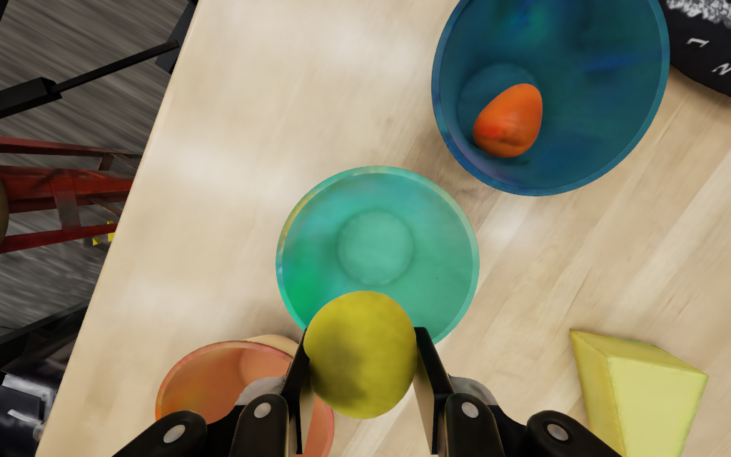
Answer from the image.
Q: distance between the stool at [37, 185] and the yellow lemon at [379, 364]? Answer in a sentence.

I get 39 in.

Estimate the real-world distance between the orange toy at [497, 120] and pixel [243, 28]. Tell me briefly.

Roughly 7 in in a straight line.

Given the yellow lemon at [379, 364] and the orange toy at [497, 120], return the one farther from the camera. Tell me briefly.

Farther: the orange toy

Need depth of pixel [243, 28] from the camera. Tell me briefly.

Approximately 7 in.

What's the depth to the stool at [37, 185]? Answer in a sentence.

The stool at [37, 185] sits about 25 in away.

